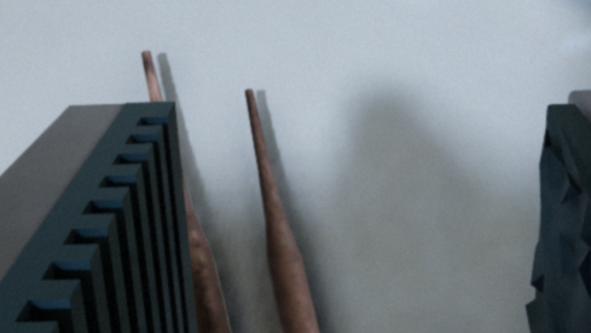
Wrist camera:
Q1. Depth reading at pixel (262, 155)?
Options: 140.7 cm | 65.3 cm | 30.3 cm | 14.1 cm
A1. 14.1 cm

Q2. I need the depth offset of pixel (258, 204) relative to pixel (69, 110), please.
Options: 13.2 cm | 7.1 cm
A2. 7.1 cm

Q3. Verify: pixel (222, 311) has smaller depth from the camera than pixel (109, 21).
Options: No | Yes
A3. Yes

